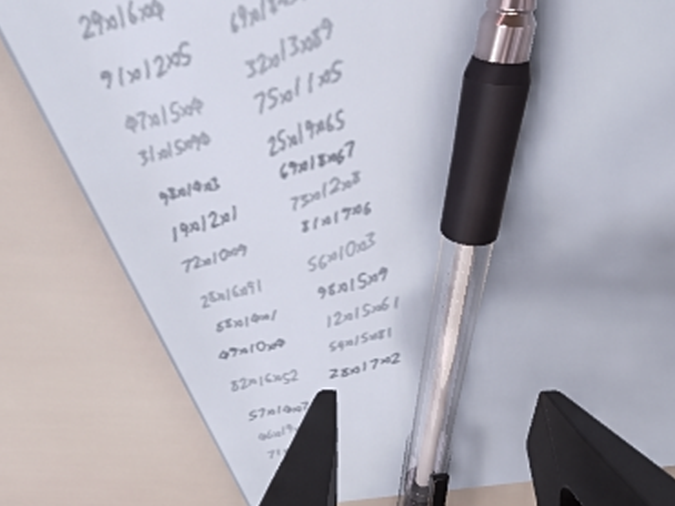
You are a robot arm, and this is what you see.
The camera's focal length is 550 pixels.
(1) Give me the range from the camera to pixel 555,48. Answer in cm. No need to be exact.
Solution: ~9 centimetres
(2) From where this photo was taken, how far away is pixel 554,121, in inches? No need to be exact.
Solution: ~4 inches
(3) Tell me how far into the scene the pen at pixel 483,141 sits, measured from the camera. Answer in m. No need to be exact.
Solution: ~0.09 metres
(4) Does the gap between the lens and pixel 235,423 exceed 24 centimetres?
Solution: no
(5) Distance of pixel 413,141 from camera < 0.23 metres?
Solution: yes
